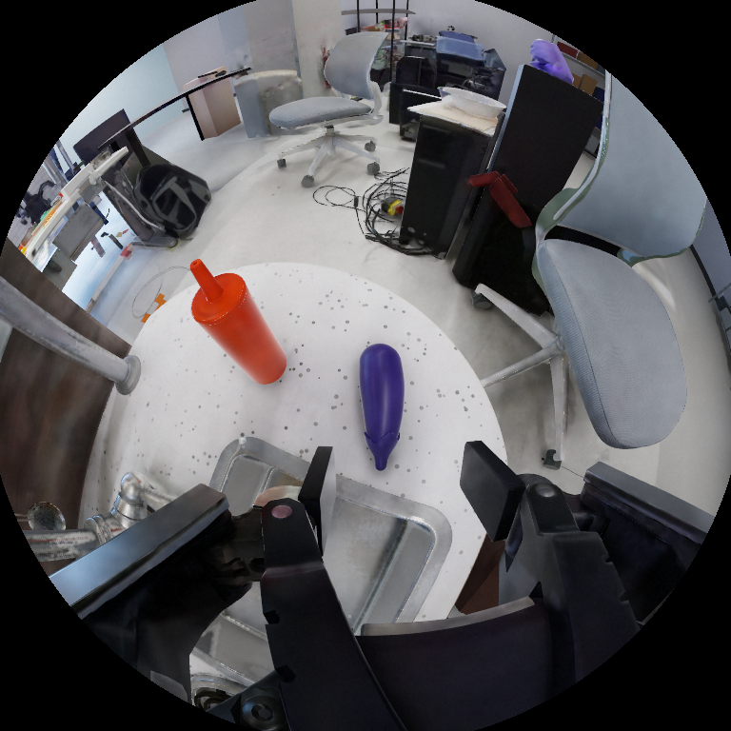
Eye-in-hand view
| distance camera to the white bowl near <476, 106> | 427 mm |
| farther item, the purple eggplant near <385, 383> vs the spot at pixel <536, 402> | the spot at pixel <536, 402> |
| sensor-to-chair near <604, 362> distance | 311 mm |
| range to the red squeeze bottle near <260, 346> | 155 mm |
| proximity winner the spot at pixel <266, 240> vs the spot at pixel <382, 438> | the spot at pixel <382, 438> |
